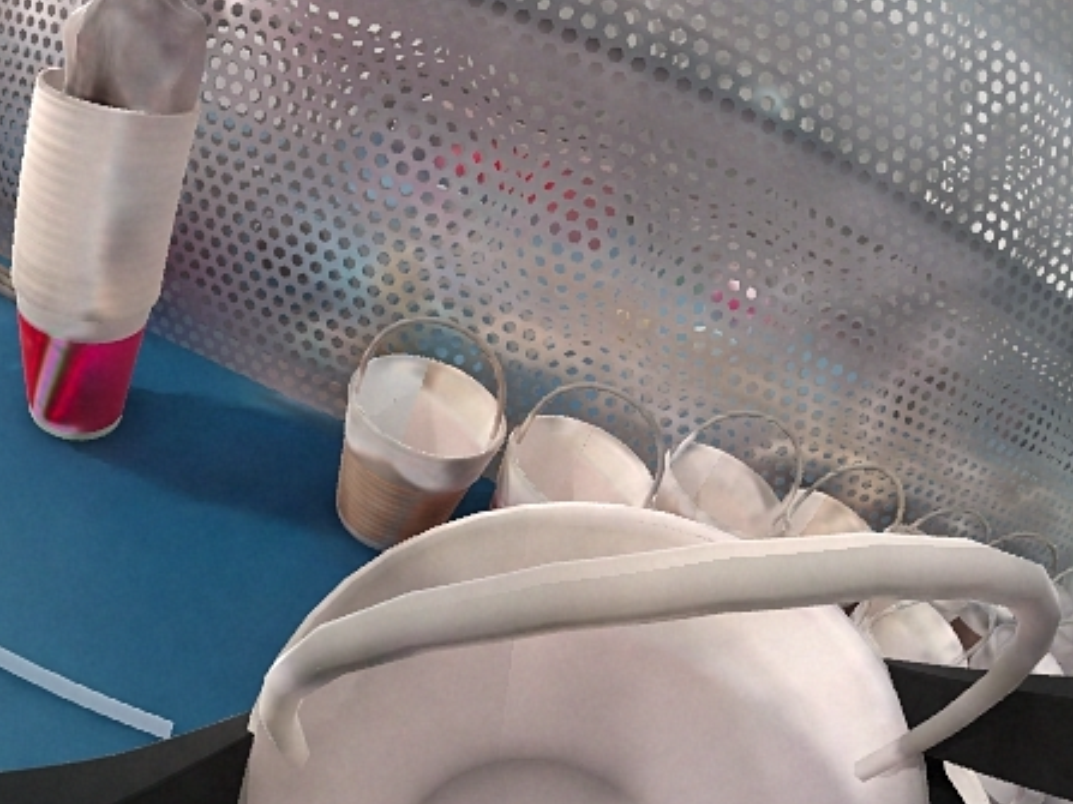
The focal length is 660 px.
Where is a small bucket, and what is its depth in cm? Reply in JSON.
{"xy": [457, 428], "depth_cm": 33.2}
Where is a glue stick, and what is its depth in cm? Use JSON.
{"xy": [142, 721], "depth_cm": 17.5}
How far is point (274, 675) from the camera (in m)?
0.039
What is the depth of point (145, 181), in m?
0.231
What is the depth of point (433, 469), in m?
0.268
